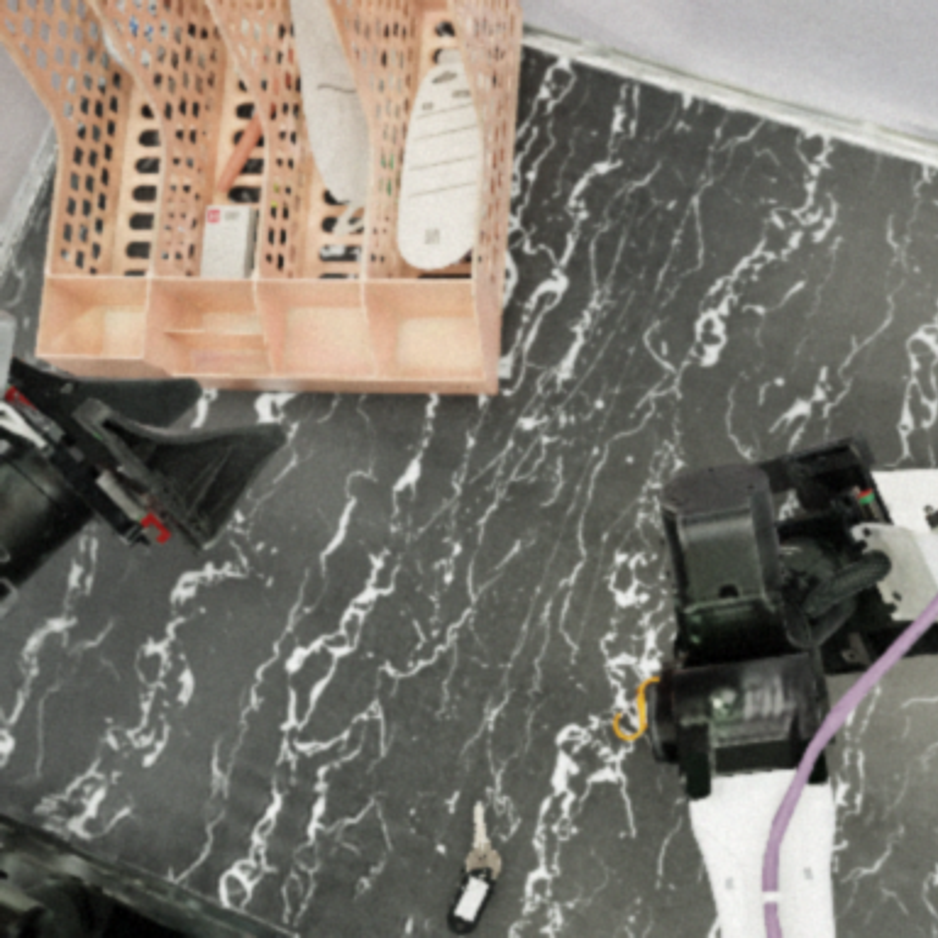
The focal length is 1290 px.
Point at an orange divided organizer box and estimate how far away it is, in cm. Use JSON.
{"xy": [223, 326], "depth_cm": 102.9}
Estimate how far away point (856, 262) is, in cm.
97.7
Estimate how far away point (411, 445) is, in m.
1.00
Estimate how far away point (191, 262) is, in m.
1.02
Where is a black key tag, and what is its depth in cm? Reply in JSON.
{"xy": [467, 905], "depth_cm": 92.9}
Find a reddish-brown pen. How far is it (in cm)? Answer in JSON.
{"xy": [233, 164], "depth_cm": 103.7}
